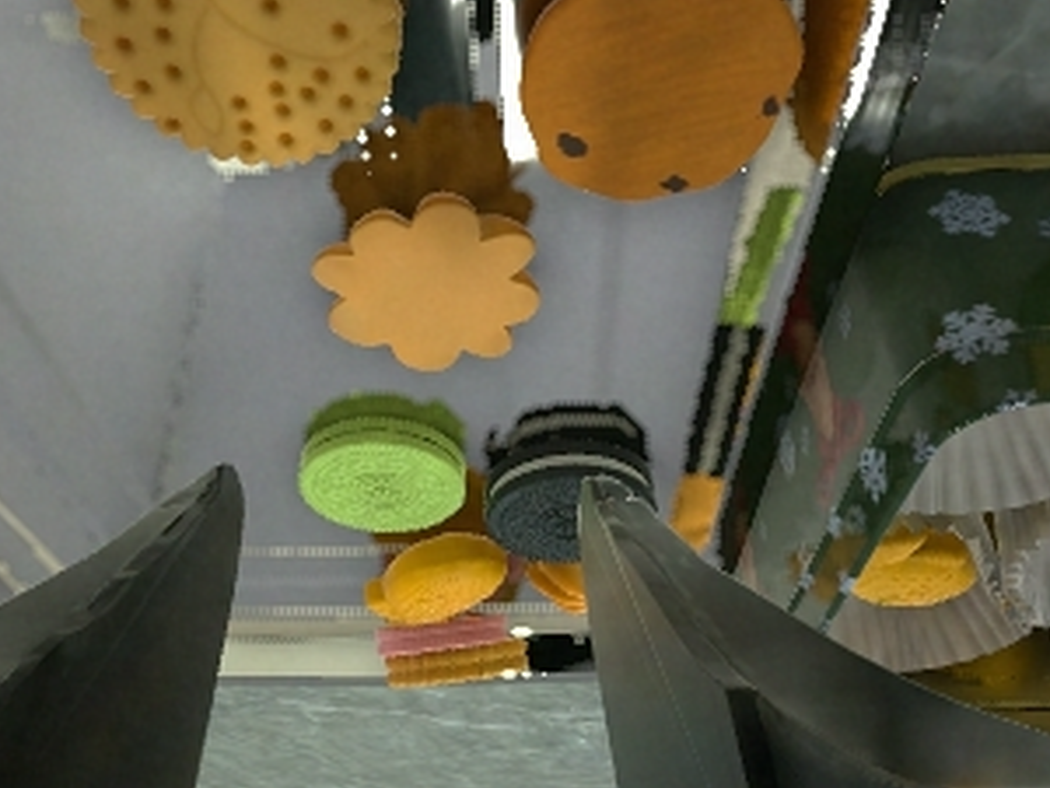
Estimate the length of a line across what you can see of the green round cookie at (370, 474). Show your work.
Physical size ~ 4.3 cm
Opposite edges: (297, 474), (464, 474)
Size in pixels = 464 - 297 = 167 px
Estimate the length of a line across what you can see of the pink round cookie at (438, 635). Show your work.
Physical size ~ 4.0 cm
Opposite edges: (381, 642), (503, 628)
Size in pixels = sqrt((503 - 381)**2 + (642 - 628)**2) = 123 px
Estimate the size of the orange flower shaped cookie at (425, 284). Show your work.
Physical size ~ 3.9 cm
Opposite edges: (333, 306), (528, 260)
Size in pixels = sqrt((528 - 333)**2 + (306 - 260)**2) = 200 px
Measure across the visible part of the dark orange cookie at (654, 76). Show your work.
Physical size ~ 4.3 cm
Opposite edges: (528, 140), (790, 9)
Size in pixels = sqrt((790 - 528)**2 + (140 - 9)**2) = 293 px
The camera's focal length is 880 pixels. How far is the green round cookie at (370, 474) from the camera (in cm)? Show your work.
Depth = focal length * physical size / size in pixels = 880 * 4.3 / 167 = 22.7 cm
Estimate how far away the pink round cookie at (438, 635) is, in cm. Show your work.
Depth = focal length * physical size / size in pixels = 880 * 4.0 / 123 = 28.6 cm
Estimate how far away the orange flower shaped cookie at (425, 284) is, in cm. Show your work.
Depth = focal length * physical size / size in pixels = 880 * 3.9 / 200 = 17.2 cm
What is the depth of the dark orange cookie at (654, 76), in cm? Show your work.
Depth = focal length * physical size / size in pixels = 880 * 4.3 / 293 = 12.9 cm
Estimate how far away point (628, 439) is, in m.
0.231
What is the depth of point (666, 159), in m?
0.147
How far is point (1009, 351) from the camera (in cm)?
13.5
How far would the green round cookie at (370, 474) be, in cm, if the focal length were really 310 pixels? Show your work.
Depth = focal length * physical size / size in pixels = 310 * 4.3 / 167 = 8.0 cm
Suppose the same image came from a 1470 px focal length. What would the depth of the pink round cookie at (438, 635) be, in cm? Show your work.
Depth = focal length * physical size / size in pixels = 1470 * 4.0 / 123 = 47.8 cm
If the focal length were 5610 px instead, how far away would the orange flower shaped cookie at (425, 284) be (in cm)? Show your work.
Depth = focal length * physical size / size in pixels = 5610 * 3.9 / 200 = 109.4 cm
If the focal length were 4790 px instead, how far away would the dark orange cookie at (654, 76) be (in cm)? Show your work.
Depth = focal length * physical size / size in pixels = 4790 * 4.3 / 293 = 70.3 cm
